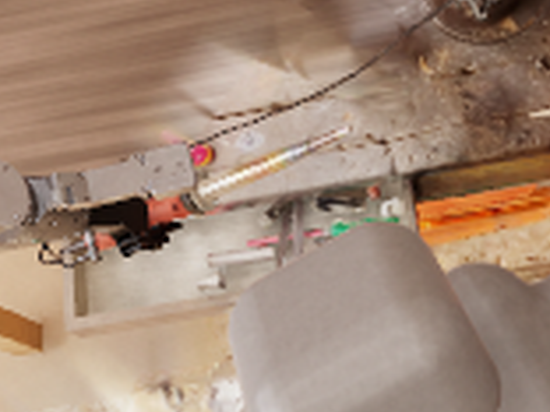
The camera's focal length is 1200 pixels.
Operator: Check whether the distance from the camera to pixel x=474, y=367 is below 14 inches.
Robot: Nope.
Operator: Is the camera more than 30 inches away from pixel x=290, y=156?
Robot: Yep.
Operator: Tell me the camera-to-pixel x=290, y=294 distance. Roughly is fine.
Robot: 30 inches.
